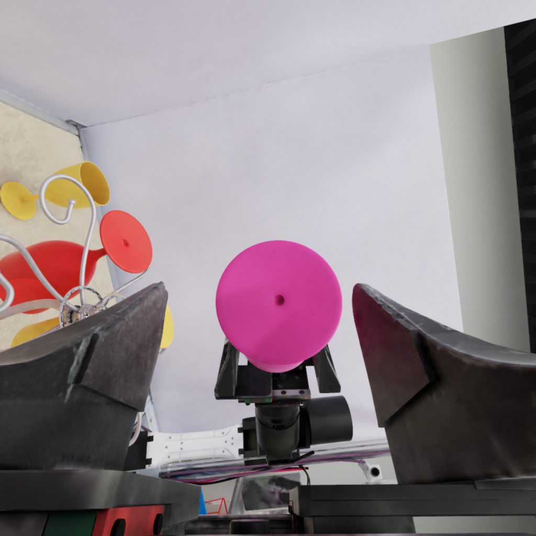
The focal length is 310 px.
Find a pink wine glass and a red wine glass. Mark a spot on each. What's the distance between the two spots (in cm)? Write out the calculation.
Pink wine glass: pixel (283, 279), depth ≈ 19.3 cm
Red wine glass: pixel (120, 246), depth ≈ 34.7 cm
Offset across the image ≈ 17.7 cm
Depth offset = 34.7 - 19.3 = 15.4 cm
Distance = sqrt(offset across the image^2 + depth offset^2) = sqrt(17.7^2 + 15.4^2) = 23.5 cm
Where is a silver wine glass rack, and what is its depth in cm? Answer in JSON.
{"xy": [72, 316], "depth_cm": 28.2}
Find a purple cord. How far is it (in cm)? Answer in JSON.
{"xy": [250, 473], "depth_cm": 88.7}
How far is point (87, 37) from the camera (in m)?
0.55
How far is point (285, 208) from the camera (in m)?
0.86
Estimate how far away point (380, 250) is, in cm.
84.1
